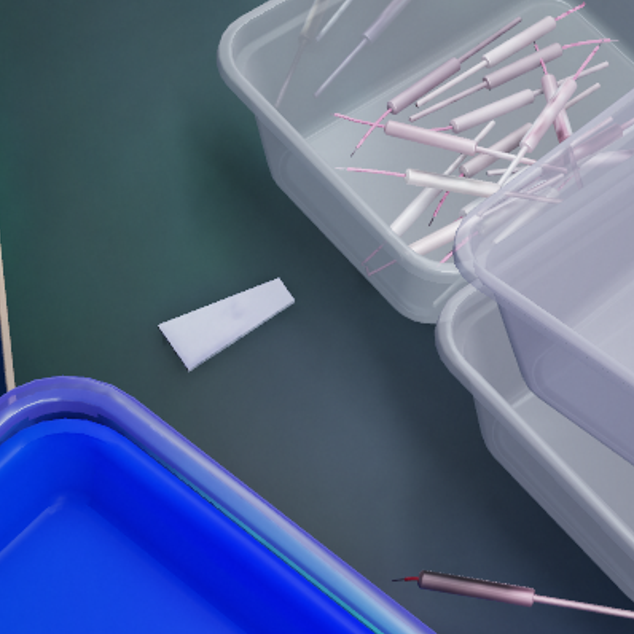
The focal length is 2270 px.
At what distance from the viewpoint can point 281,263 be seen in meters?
0.842

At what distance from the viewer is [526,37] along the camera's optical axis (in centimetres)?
90.0

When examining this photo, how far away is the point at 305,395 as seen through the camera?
81.1 cm

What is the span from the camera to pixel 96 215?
84.7 centimetres

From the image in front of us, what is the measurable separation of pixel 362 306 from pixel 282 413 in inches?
2.17

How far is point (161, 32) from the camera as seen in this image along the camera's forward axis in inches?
35.36

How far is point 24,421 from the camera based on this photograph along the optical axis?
0.672 m

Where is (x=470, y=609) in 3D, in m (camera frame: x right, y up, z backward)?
(0.052, -0.099, -0.770)

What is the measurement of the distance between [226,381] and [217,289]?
0.040 meters

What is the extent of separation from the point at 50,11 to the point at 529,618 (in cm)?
31.4

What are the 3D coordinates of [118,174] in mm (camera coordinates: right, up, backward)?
(-75, 54, -858)

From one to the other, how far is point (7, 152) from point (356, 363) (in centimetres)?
15.9

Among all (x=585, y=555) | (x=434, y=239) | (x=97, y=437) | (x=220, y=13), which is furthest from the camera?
(x=220, y=13)

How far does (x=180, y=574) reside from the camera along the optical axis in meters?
0.670

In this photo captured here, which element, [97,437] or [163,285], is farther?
[163,285]

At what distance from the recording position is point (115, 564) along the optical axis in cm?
67.3

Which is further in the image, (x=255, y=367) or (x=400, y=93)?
(x=400, y=93)
